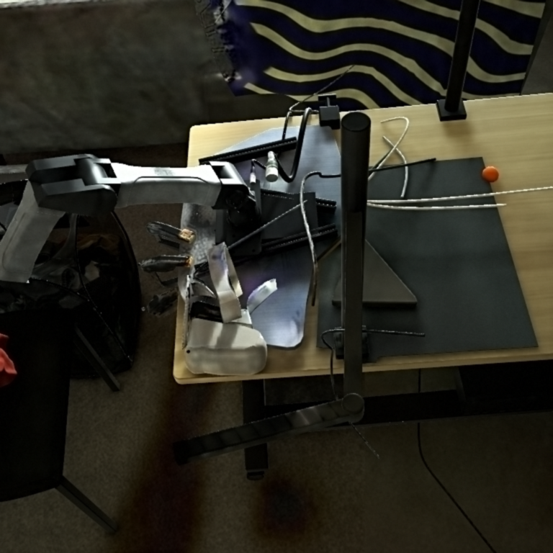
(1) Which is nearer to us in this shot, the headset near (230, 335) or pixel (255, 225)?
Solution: The headset near (230, 335).
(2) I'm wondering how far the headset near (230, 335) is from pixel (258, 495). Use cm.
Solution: 83 centimetres.
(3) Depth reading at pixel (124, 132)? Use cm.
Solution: 232 centimetres.
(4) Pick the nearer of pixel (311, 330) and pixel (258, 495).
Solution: Pixel (311, 330).
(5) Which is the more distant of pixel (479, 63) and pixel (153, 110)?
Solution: Pixel (153, 110).
